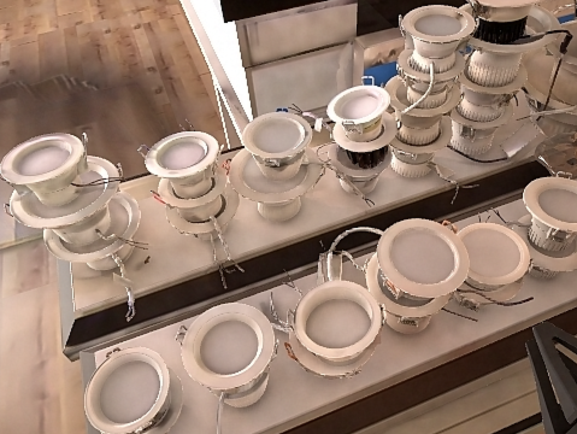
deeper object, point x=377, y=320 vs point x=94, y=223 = point x=94, y=223
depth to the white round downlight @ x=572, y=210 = 56.3 centimeters
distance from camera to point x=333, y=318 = 50.5 centimeters
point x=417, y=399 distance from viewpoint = 57.2 centimeters
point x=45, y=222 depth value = 58.2 centimeters
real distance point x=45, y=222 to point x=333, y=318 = 35.3 centimeters
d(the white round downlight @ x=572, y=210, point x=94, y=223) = 58.6 centimeters
